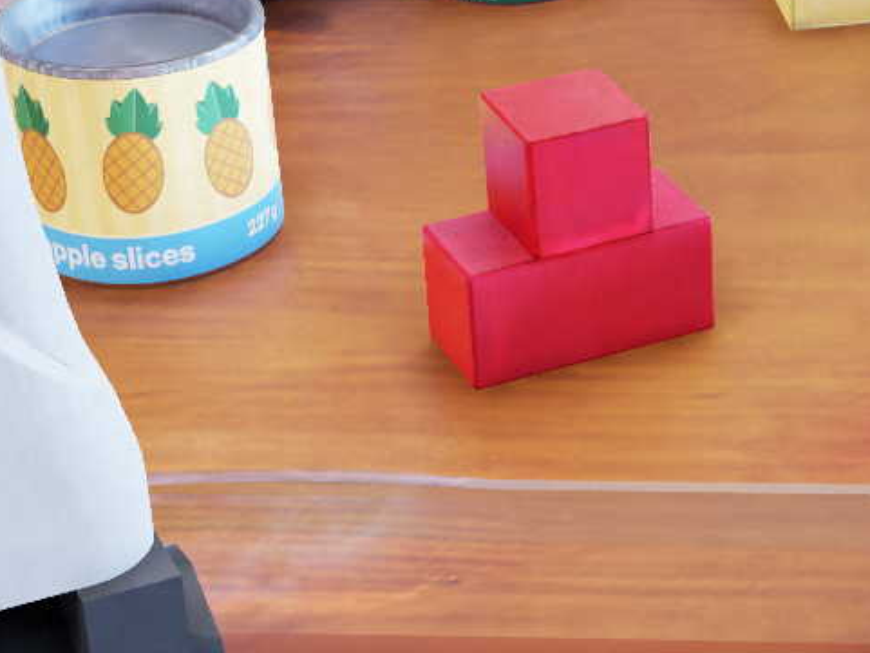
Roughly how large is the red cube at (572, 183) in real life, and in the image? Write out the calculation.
Actual span ≈ 4.1 cm
Endpoints: (549, 78), (587, 247)
Span in the image = √((587 − 549)² + (247 − 78)²) = 173 px
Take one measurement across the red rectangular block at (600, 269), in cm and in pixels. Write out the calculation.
Actual span ≈ 6.7 cm
Endpoints: (429, 313), (712, 242)
Span in the image = √((712 − 429)² + (313 − 242)²) = 292 px
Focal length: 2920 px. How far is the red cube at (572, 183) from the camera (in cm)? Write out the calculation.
Depth = focal length × actual span ÷ span in the image = 2920 × 4.1 ÷ 173 = 69.2 cm
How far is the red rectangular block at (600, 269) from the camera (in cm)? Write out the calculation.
Depth = focal length × actual span ÷ span in the image = 2920 × 6.7 ÷ 292 = 67.0 cm
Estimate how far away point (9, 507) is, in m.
0.332
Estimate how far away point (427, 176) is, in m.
0.757
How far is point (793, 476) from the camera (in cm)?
62.7
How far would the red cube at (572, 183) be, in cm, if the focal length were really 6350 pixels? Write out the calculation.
Depth = focal length × actual span ÷ span in the image = 6350 × 4.1 ÷ 173 = 150.5 cm
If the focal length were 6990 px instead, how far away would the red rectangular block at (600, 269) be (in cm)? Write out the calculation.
Depth = focal length × actual span ÷ span in the image = 6990 × 6.7 ÷ 292 = 160.4 cm
